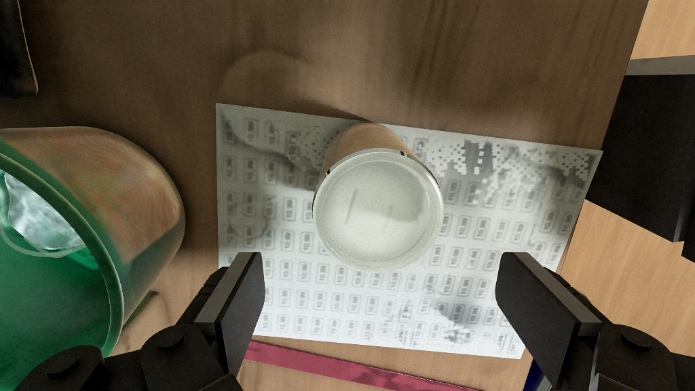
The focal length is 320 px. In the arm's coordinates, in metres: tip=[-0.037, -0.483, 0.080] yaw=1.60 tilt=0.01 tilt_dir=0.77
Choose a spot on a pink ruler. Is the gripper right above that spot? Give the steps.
Pink ruler: pixel (262, 349)
Where the gripper would land: (370, 218)
Offset right in the image ~ -0.095 m
Offset up in the image ~ -0.180 m
Image right, in the arm's axes = (cos(yaw), sin(yaw)) = (cos(1.60), sin(1.60)) = (-0.029, 1.000)
Image up, in the arm's axes = (-sin(yaw), cos(yaw)) = (-1.000, -0.029)
Move = offset right * image right + offset up * image up = -0.095 * (-0.029, 1.000) + (-0.180) * (-1.000, -0.029) = (0.183, -0.090) m
Goal = tip + move = (-0.037, -0.483) + (0.183, -0.090) = (0.146, -0.573) m
Distance to move = sqrt(0.183**2 + (-0.090)**2) = 0.204 m
Lined up (within 0.02 m)? 0.204 >= 0.02, so no
